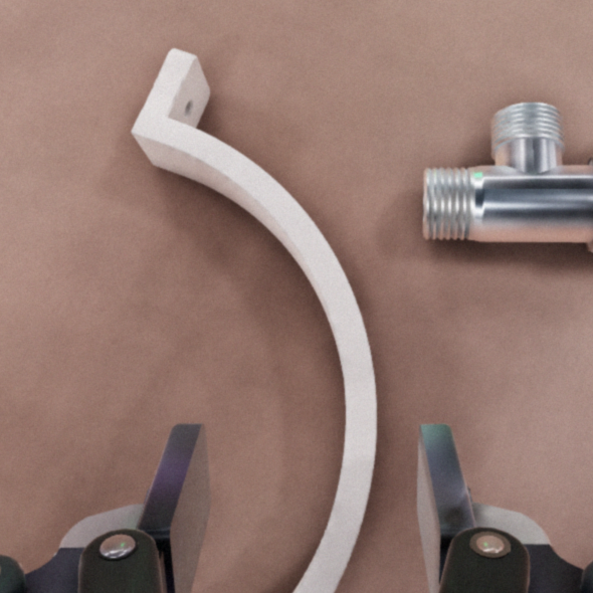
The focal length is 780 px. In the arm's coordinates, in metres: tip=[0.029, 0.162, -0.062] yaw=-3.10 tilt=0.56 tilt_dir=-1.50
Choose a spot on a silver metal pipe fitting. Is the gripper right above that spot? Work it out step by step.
Silver metal pipe fitting: at (490, 208)
Where the gripper would land: (315, 455)
Offset right in the picture ~ 0.046 m
Offset up in the picture ~ 0.061 m
Picture right, in the arm's axes = (cos(yaw), sin(yaw)) = (cos(-3.10), sin(-3.10)) = (-0.999, -0.042)
Picture up, in the arm's axes = (-sin(yaw), cos(yaw)) = (0.042, -0.999)
Move = offset right * picture right + offset up * picture up = 0.046 * (-0.999, -0.042) + 0.061 * (0.042, -0.999) = (-0.043, -0.063) m
Target = tip + move = (0.029, 0.162) + (-0.043, -0.063) = (-0.014, 0.099) m
Length of the move = sqrt((-0.043)**2 + (-0.063)**2) = 0.076 m
Lined up (within 0.02 m)? 0.076 >= 0.02, so no
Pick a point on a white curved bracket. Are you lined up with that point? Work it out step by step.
White curved bracket: at (212, 160)
Where the gripper would land: (315, 455)
Offset right in the picture ~ -0.026 m
Offset up in the picture ~ 0.073 m
Picture right, in the arm's axes = (cos(yaw), sin(yaw)) = (cos(-3.10), sin(-3.10)) = (-0.999, -0.042)
Picture up, in the arm's axes = (-sin(yaw), cos(yaw)) = (0.042, -0.999)
Move = offset right * picture right + offset up * picture up = -0.026 * (-0.999, -0.042) + 0.073 * (0.042, -0.999) = (0.029, -0.072) m
Target = tip + move = (0.029, 0.162) + (0.029, -0.072) = (0.058, 0.090) m
Length of the move = sqrt(0.029**2 + (-0.072)**2) = 0.078 m
Lined up (within 0.02 m)? 0.078 >= 0.02, so no
